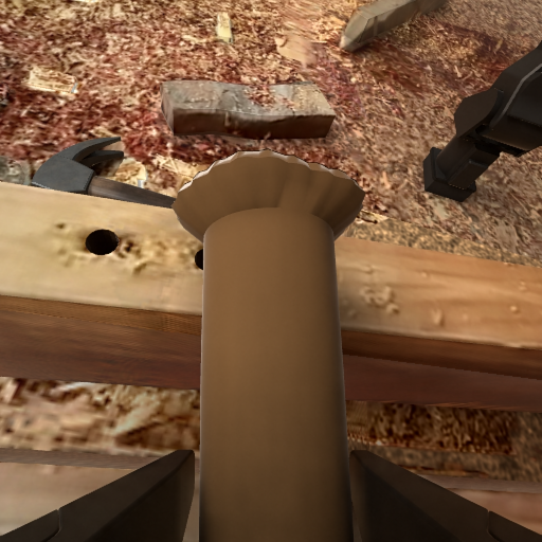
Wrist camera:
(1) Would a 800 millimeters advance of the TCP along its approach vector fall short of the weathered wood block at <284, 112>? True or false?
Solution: false
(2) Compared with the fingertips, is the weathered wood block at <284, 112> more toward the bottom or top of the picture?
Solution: top
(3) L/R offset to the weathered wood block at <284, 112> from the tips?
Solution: 1.8 centimeters right
